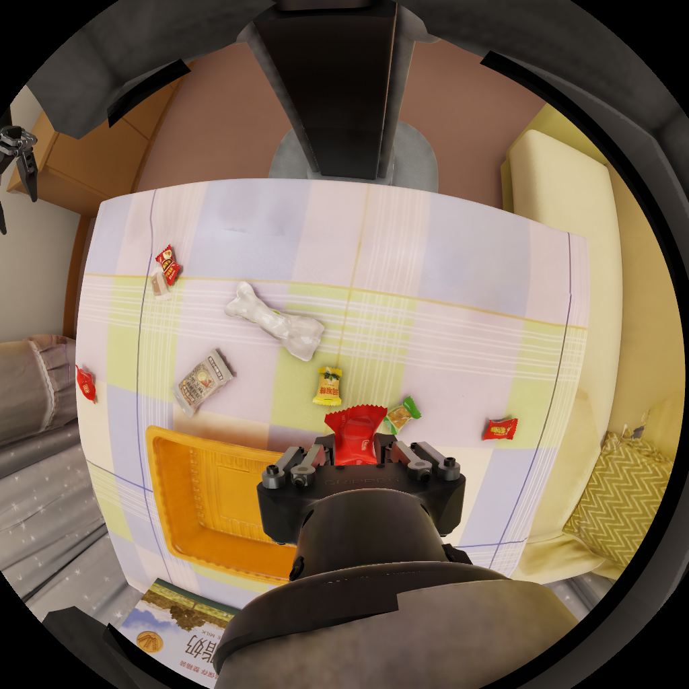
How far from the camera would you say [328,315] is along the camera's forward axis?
30.9 cm

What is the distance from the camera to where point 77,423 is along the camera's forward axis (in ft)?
3.14

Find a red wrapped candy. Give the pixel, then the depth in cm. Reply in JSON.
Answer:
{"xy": [169, 265], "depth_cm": 29.6}

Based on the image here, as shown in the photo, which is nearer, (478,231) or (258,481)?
(478,231)

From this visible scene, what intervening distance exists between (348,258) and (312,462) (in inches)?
9.21

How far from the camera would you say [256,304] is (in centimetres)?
29.2

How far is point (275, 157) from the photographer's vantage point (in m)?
0.78

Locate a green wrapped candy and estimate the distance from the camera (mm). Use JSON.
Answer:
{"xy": [395, 423], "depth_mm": 298}

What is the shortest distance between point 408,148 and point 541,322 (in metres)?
0.74

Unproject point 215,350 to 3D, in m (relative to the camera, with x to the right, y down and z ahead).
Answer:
(-0.149, 0.007, 0.306)

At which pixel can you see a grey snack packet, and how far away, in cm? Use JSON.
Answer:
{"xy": [187, 389], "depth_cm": 30.0}

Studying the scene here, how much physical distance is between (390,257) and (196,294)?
23.5 cm

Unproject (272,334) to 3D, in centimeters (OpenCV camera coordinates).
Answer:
(-7.7, -1.1, 29.4)

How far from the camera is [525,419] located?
0.30 m

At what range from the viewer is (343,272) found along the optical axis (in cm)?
30.4

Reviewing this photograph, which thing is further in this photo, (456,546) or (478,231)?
(456,546)

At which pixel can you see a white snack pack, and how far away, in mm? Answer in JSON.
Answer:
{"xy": [307, 330], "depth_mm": 303}

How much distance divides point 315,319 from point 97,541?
0.94m

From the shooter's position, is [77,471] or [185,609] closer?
[185,609]

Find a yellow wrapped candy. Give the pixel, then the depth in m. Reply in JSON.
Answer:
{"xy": [328, 383], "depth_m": 0.301}

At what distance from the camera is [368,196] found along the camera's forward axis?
29.7 centimetres

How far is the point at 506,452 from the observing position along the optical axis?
306 mm
